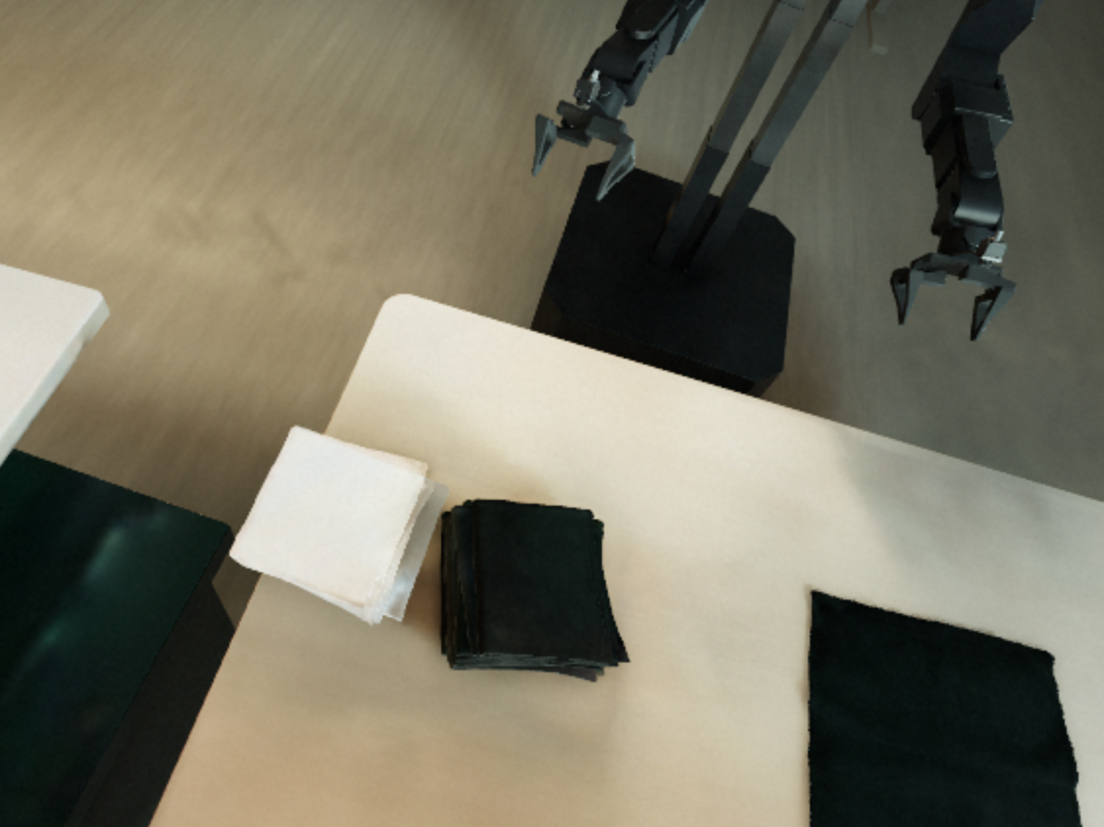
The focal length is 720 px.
What's the actual width across the folded white towel at pixel x=320, y=502, in metres? Digits only. 0.149
Give me the depth of the black towel at pixel x=946, y=784. I need it in metres. Digits only. 0.780
Can you tell how far the folded white towel at pixel x=320, y=502 is from the camera, in metres? Digits only. 0.721
